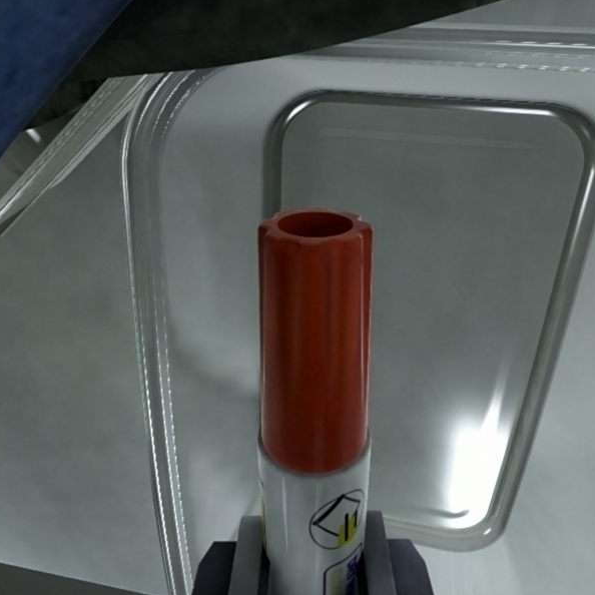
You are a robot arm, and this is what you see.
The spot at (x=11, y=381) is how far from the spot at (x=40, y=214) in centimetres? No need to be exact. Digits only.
8
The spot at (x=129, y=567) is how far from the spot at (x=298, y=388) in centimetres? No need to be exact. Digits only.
22
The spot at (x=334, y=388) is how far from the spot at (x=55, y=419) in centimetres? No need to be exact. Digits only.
17
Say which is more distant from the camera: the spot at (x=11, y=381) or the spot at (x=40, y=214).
spot at (x=11, y=381)
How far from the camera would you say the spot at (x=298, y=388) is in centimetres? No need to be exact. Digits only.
7
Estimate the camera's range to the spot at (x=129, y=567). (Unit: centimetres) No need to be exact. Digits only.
24
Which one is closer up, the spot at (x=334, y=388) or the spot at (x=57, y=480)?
spot at (x=334, y=388)
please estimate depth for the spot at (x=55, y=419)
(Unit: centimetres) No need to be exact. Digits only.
20
